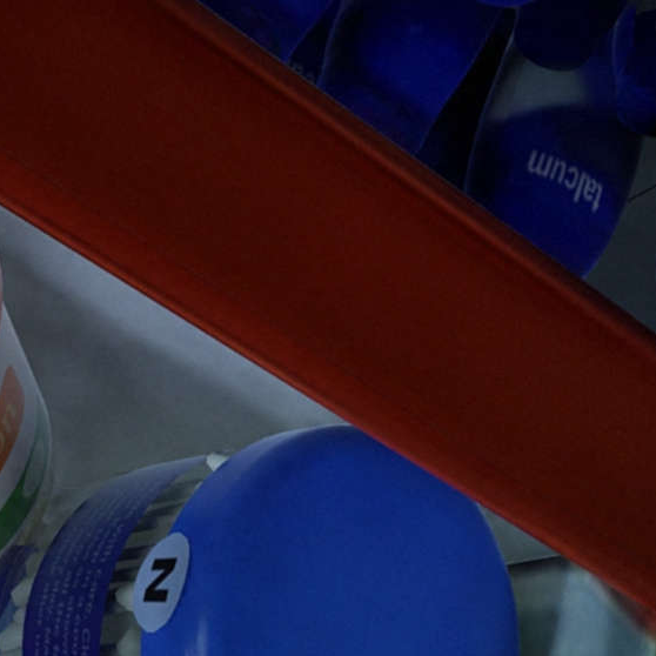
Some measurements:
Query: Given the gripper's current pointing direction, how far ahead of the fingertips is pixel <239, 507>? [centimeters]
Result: 3.9 centimetres
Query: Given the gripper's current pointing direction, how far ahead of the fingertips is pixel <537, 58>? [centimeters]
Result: 29.3 centimetres
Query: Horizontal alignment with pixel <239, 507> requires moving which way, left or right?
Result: left
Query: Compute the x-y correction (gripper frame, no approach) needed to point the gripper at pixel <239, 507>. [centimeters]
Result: left by 1.1 centimetres, down by 1.0 centimetres
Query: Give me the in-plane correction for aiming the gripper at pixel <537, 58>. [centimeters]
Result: right by 7.8 centimetres, up by 0.8 centimetres
